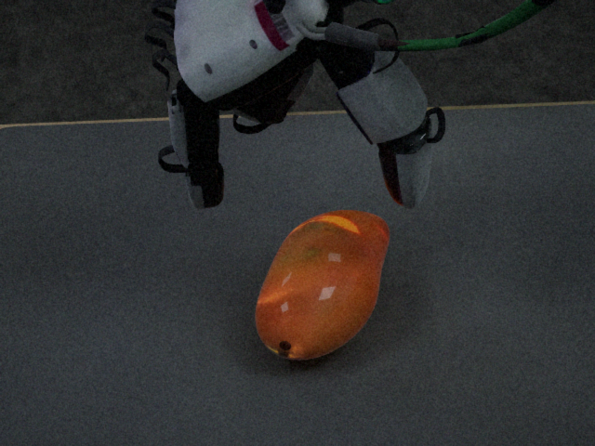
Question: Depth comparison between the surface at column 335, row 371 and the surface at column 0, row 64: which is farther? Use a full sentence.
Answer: Between the surface at column 335, row 371 and the surface at column 0, row 64, the more distant from the lens is the surface at column 0, row 64.

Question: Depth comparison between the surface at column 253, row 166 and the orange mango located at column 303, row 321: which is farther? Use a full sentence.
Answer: Between the surface at column 253, row 166 and the orange mango located at column 303, row 321, the more distant from the lens is the surface at column 253, row 166.

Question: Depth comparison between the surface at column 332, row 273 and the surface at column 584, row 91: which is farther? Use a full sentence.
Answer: Between the surface at column 332, row 273 and the surface at column 584, row 91, the more distant from the lens is the surface at column 584, row 91.

